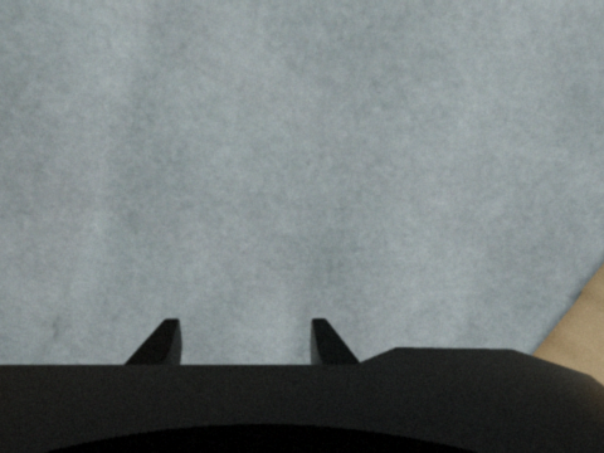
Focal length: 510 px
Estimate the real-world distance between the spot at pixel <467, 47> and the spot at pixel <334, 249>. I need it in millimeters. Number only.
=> 100
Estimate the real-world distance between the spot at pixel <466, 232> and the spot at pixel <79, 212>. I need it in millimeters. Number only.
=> 172
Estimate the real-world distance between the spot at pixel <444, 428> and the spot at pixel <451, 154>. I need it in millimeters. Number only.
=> 220
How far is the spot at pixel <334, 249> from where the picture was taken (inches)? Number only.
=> 9.2
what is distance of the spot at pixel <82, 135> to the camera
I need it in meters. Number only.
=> 0.208
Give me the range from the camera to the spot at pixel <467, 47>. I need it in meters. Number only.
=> 0.212
